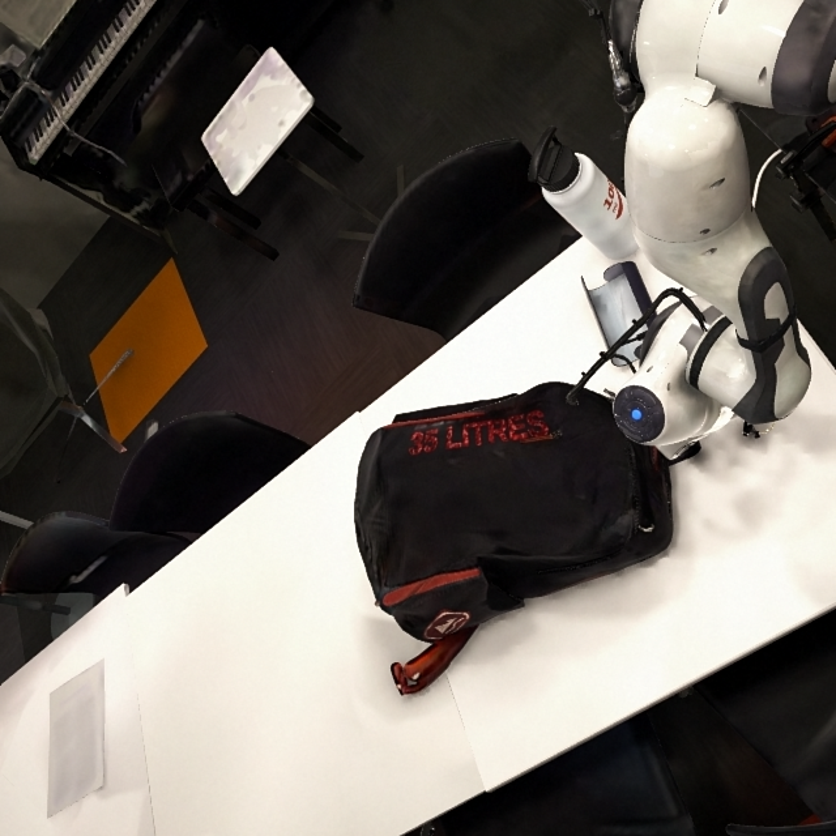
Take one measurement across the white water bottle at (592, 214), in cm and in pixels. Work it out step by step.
Real size ≈ 8.8 cm
Edge pixels: (577, 230), (617, 190)
Size in pixels = √((617 - 577)² + (230 - 190)²) = 57 px
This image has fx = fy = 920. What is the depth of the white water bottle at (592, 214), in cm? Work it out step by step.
Distance from the camera = focal length × real size / size in pixels = 920 × 8.8 / 57 = 142.0 cm
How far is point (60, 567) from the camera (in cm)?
249.0
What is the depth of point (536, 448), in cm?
139.6
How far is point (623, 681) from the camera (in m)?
1.330
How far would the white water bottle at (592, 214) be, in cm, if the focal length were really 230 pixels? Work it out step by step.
Distance from the camera = focal length × real size / size in pixels = 230 × 8.8 / 57 = 35.5 cm
